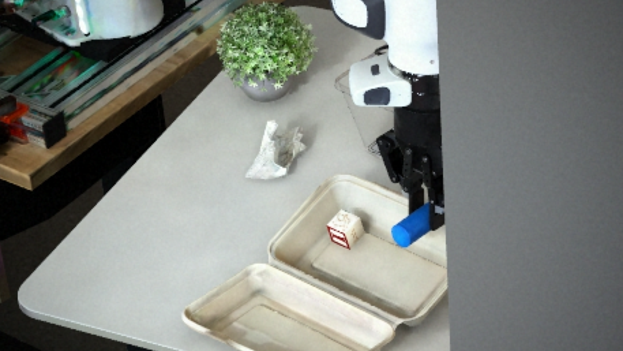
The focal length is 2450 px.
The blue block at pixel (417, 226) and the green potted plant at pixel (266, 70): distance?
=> 0.48 metres or so.
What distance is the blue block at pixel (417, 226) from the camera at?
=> I'd say 2.86 metres.
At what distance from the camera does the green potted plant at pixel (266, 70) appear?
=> About 3.26 metres from the camera.
